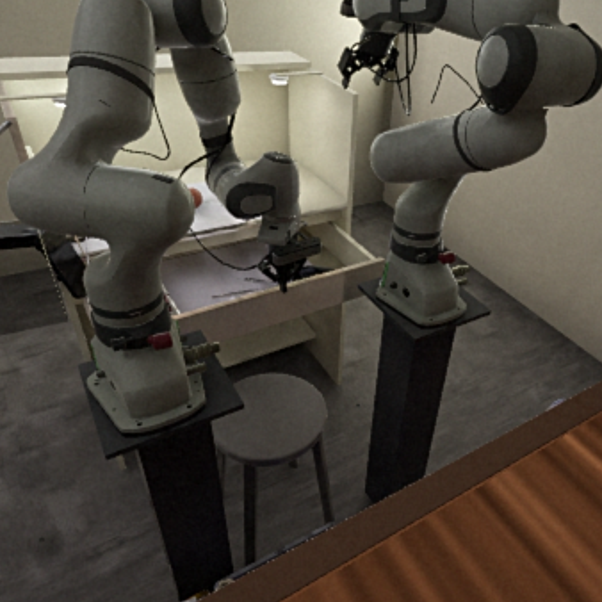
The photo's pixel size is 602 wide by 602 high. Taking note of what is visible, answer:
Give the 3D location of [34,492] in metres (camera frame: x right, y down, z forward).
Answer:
(-0.800, 0.597, 1.822)

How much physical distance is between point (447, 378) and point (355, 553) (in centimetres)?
171.5

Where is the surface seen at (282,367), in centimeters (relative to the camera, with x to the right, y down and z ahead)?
(-5.6, 27.9, 225.1)

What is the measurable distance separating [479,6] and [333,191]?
96.5 cm

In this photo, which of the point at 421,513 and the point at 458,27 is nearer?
the point at 421,513

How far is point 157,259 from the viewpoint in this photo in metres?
0.868

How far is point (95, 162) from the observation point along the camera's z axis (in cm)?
82.4

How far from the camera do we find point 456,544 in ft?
1.825

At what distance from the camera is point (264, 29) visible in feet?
8.745

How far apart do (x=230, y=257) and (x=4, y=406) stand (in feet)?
3.432

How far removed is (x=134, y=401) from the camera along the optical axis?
2.999 ft

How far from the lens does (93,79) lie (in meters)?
0.780

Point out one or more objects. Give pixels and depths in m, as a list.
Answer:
- stool (276,426): 1.399 m

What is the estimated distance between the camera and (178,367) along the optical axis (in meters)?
0.942

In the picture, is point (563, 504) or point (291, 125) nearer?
point (563, 504)

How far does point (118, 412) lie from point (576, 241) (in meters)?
2.026

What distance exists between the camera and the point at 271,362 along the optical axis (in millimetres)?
2279

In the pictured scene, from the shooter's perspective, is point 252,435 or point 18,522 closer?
point 252,435
